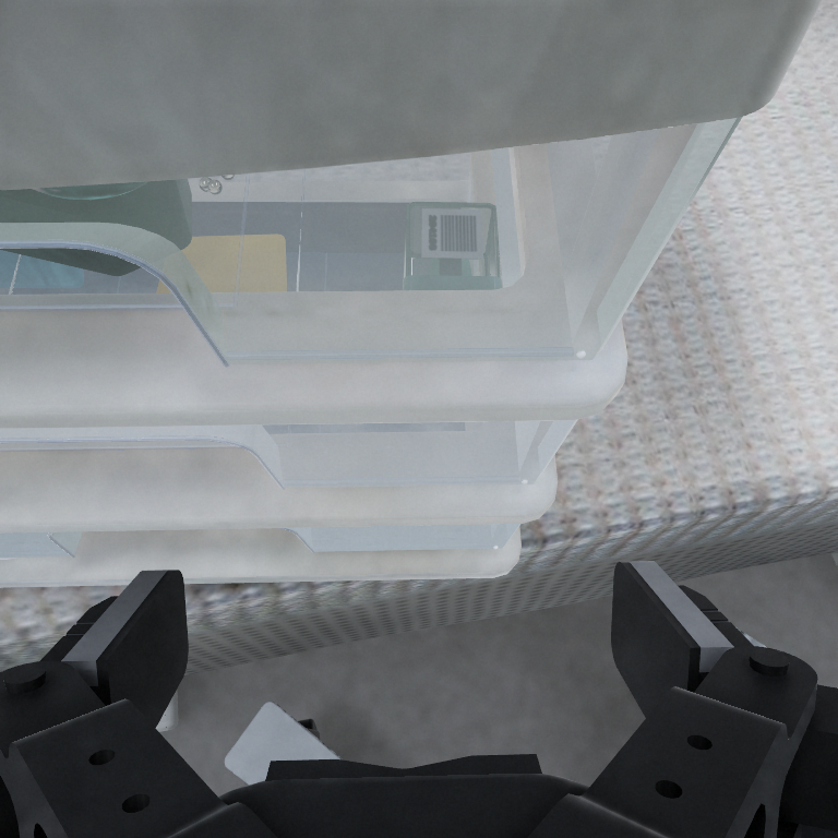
In the wrist camera image, does the gripper need to move up or down to point straight at the spot at (759, 154)? -> Up in the wrist-cam view.
In the approach direction, what's the distance between the fingertips and the spot at (449, 590)? -> Something like 126 millimeters.
How far would the fingers have to move in a straight line to touch the spot at (770, 548)? -> approx 249 millimeters
Sighting down the gripper, is the spot at (449, 590) within 33 millimeters of that line? -> No.
Is the gripper going to be short of the spot at (759, 154) even after moving 100 millimeters in the direction it points? -> Yes.
